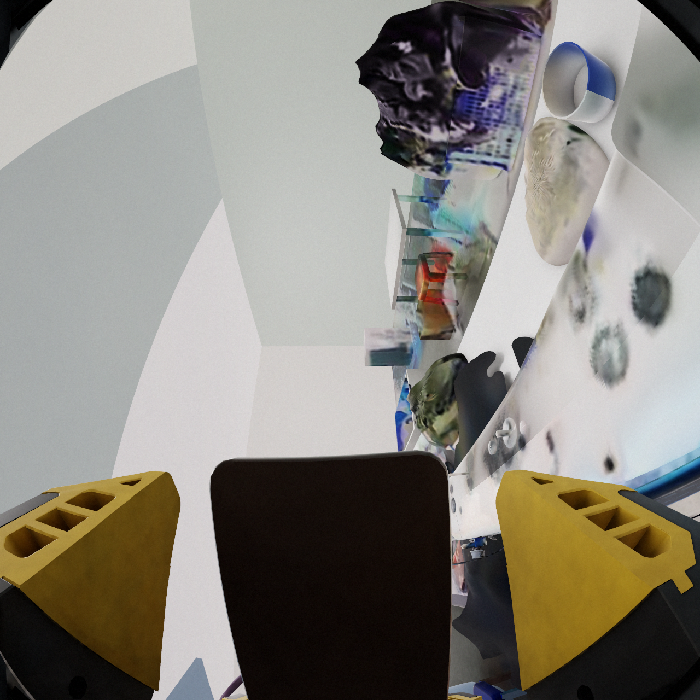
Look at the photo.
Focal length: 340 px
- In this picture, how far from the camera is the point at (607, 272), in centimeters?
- I'd say 12.5 centimeters.
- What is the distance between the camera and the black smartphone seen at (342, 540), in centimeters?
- Approximately 9.7 centimeters.
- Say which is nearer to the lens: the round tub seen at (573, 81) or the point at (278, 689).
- The point at (278, 689) is the nearer one.
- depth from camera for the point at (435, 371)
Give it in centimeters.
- Around 96.0 centimeters.
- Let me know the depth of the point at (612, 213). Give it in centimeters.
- Estimated at 11.6 centimeters.
